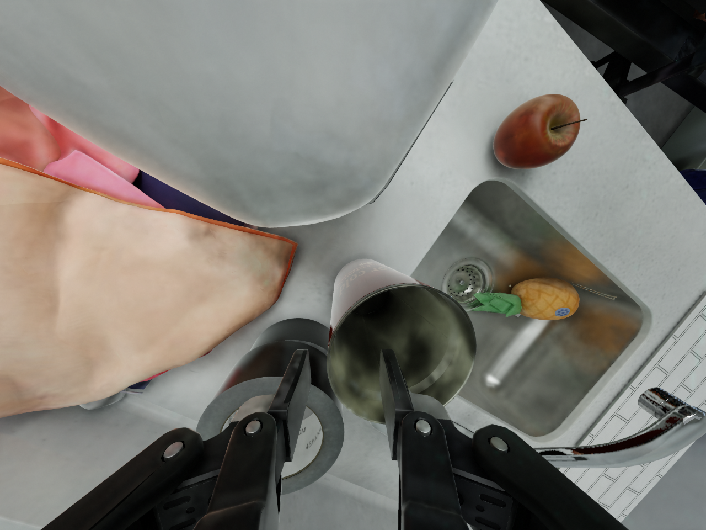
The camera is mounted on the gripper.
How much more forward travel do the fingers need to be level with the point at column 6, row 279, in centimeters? 4 cm
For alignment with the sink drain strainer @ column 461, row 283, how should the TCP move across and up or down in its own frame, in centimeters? 24 cm right, then 6 cm down
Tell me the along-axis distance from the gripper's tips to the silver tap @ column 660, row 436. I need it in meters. 0.03 m
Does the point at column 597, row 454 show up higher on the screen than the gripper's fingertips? no
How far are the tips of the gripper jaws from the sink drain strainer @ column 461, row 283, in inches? 17 in
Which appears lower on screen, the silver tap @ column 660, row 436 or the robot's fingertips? the silver tap @ column 660, row 436
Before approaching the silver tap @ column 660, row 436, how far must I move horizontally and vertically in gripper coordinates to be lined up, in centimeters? 23 cm right, then 8 cm down
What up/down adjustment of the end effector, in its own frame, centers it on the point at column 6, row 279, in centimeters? 3 cm up
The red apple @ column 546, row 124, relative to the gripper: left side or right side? right
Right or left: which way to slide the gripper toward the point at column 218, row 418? left
